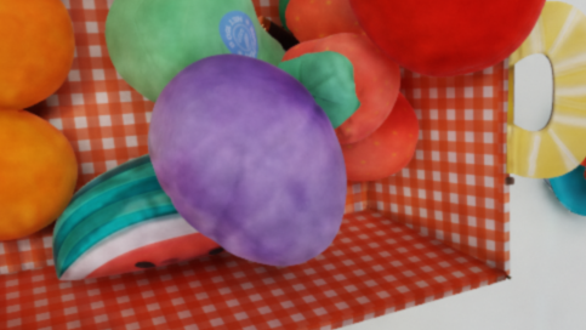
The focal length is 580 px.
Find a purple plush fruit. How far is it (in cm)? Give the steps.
Location: (214, 151)
Endpoints: (182, 69), (319, 253)
Apparent size = √((319 - 182)² + (253 - 69)²) = 229 px
Real size ≈ 8.4 cm
Distance = focal length × real size / apparent size = 580 × 8.4 / 229 = 21.3 cm
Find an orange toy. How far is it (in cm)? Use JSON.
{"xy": [27, 41], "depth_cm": 21.7}
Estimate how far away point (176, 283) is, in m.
0.264
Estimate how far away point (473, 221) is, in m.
0.291
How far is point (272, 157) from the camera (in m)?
0.199
